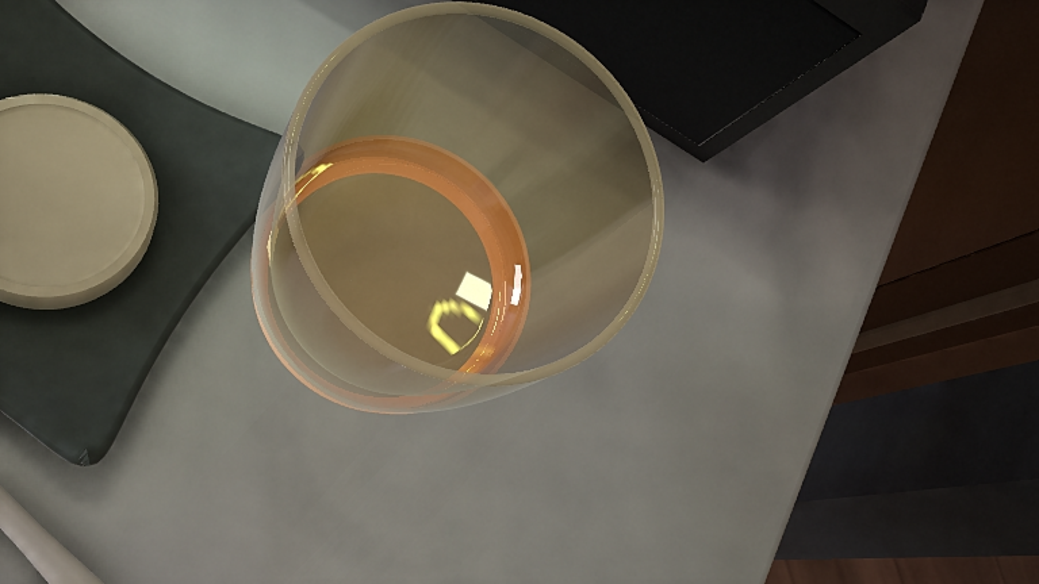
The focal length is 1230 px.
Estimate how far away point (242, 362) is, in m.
0.279
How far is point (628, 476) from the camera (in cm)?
30.5
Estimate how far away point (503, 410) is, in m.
0.298
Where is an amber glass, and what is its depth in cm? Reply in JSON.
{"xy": [460, 226], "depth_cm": 29.0}
